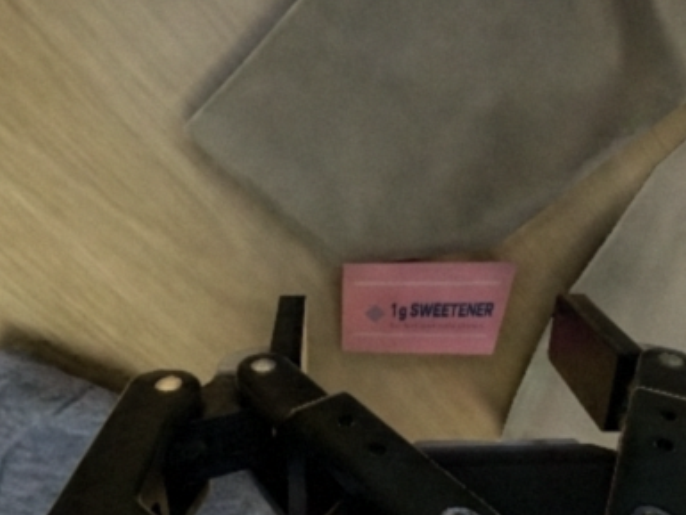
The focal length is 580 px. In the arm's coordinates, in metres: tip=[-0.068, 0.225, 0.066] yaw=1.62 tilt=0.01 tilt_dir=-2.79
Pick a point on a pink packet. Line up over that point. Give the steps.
Pink packet: at (460, 309)
Going straight down, the gripper lands at: (414, 285)
Offset right in the picture ≈ 0.017 m
Offset up in the picture ≈ -0.009 m
Picture right, in the arm's axes = (cos(yaw), sin(yaw)) = (cos(1.62), sin(1.62)) = (-0.049, 0.999)
Picture up, in the arm's axes = (-sin(yaw), cos(yaw)) = (-0.999, -0.049)
Move = offset right × picture right + offset up × picture up = 0.017 × (-0.049, 0.999) + (-0.009) × (-0.999, -0.049) = (0.008, 0.017) m
New position = tip + move = (-0.068, 0.225) + (0.008, 0.017) = (-0.060, 0.242) m
Length of the move = √(0.008² + 0.017²) = 0.019 m
Lined up before moving (within 0.02 m)? 0.019 < 0.02, so yes
